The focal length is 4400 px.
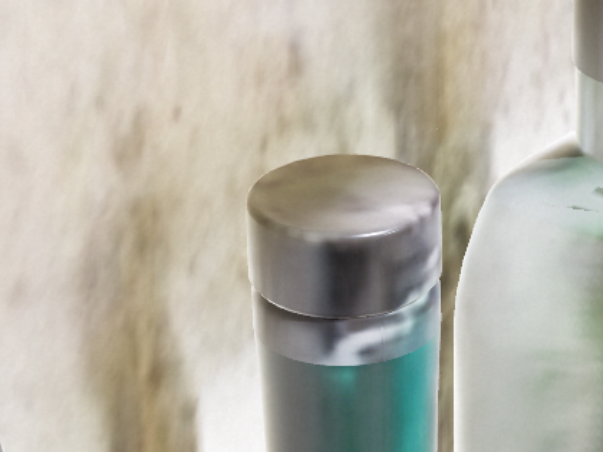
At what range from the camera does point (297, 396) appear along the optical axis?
0.703m

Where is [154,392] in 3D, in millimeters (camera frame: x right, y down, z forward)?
(-25, 29, 754)

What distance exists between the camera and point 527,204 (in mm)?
800

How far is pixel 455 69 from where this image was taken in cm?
84.7

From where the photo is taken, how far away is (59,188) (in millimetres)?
710

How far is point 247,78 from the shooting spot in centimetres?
76.5

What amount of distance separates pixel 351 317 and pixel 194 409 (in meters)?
0.081

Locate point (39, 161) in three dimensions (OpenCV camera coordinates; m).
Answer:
(-0.042, -0.010, 0.702)

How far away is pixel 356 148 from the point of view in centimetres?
81.2

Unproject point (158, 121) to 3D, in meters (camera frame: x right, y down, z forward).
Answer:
(-0.024, -0.018, 0.737)

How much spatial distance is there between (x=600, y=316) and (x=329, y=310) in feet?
0.366

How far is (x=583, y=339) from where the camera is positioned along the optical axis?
0.796m

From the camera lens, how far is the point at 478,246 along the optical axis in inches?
31.84

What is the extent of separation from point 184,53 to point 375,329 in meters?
0.072

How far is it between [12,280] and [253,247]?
0.039 metres

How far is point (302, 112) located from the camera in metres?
0.788
